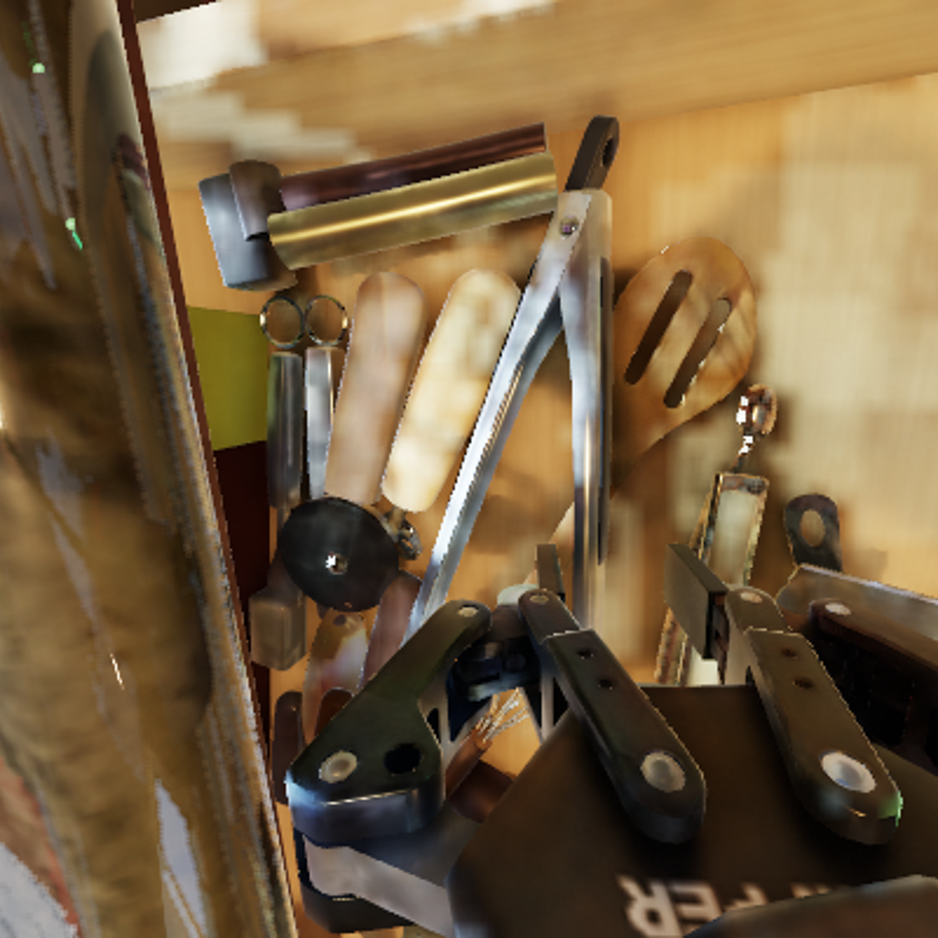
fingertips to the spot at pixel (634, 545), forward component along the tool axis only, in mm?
39 mm.
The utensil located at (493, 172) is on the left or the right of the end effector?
Left.
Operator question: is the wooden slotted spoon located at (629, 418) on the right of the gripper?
Yes.
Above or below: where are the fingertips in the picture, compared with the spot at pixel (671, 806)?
Above.
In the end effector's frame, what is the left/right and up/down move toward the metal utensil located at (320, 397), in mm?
Left 125 mm; up 57 mm.
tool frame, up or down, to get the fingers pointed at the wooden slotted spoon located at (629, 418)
Up.
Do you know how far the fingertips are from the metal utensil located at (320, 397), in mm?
149 mm.
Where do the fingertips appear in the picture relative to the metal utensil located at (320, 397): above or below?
Below.
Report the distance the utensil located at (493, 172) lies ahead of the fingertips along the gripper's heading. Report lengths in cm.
2.2 cm.
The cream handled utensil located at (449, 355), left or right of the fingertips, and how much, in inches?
Left 2.4 in.
